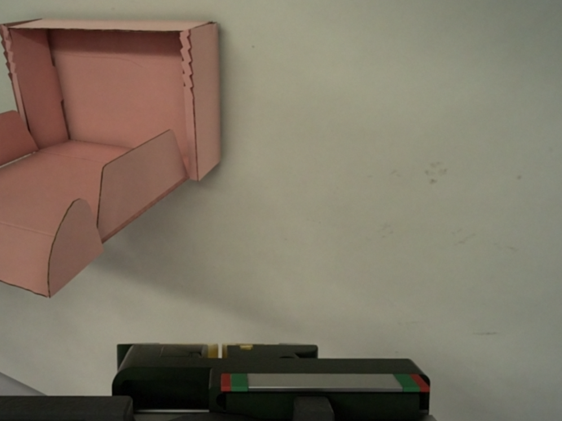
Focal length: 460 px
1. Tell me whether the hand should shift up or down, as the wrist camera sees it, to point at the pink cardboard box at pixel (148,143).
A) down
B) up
B
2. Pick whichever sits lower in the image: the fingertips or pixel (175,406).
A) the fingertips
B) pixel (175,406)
B
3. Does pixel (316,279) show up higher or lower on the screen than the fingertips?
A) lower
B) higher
B
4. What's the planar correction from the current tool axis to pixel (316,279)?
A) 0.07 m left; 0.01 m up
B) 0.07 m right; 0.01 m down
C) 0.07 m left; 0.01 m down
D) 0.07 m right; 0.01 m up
B
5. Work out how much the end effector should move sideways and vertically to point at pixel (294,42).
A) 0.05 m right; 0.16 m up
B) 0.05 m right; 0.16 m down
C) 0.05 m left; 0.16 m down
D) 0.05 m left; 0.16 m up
A
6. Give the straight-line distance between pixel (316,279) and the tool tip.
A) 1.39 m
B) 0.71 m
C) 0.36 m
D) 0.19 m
D
